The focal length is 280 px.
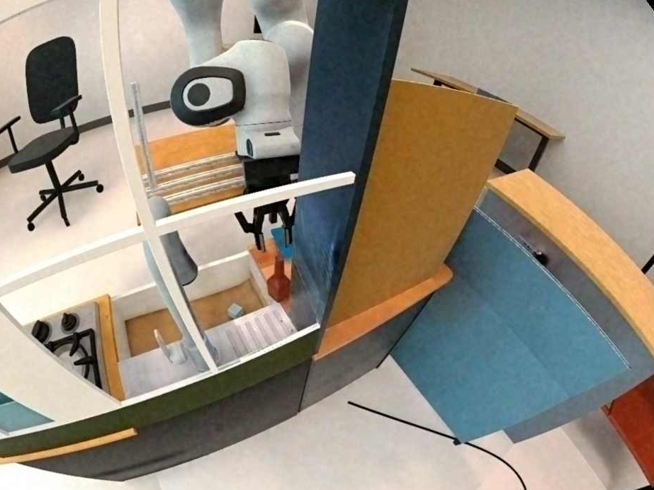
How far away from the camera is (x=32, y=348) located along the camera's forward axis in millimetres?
122

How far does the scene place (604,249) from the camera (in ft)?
1.826

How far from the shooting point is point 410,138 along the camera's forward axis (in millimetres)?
266

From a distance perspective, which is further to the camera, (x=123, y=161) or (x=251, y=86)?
(x=251, y=86)

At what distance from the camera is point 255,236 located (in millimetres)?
469

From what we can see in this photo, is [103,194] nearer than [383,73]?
No

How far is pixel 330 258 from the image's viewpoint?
29.3 cm

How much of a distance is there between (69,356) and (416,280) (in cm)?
68.9

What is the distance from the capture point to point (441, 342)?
0.728m

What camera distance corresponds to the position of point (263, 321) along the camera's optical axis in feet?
1.549

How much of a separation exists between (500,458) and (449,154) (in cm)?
110.1

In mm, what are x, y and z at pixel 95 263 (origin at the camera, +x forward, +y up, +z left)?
(1080, -91, 1163)

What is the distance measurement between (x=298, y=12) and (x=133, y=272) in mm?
1227

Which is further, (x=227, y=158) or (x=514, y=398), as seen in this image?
(x=227, y=158)

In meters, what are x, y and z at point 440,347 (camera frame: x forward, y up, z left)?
(0.734, -0.295, -0.329)

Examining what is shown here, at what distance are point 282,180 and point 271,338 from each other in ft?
0.846

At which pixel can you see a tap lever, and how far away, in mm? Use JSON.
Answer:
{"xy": [176, 350], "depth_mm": 341}

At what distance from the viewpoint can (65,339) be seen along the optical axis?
1.086 ft
